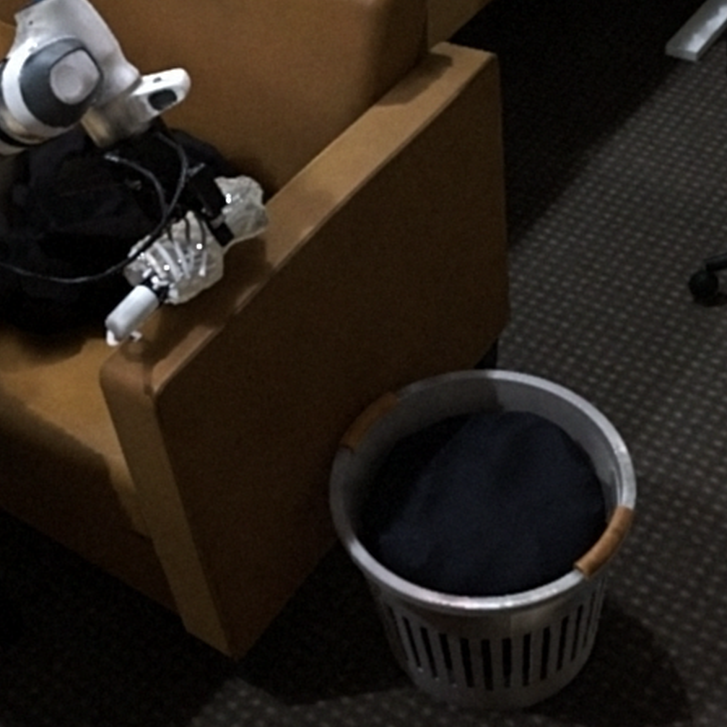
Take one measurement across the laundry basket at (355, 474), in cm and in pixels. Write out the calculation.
Real size ≈ 48.2 cm
Edge pixels: (420, 687), (520, 374)
Apparent size = √((520 - 420)² + (687 - 374)²) = 329 px
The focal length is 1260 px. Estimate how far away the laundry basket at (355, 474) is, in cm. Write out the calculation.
Distance from the camera = focal length × real size / apparent size = 1260 × 48.2 / 329 = 184.6 cm
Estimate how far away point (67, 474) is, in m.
1.748
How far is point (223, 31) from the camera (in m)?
1.901
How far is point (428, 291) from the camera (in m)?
1.921
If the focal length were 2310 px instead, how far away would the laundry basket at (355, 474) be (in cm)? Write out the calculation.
Distance from the camera = focal length × real size / apparent size = 2310 × 48.2 / 329 = 338.4 cm
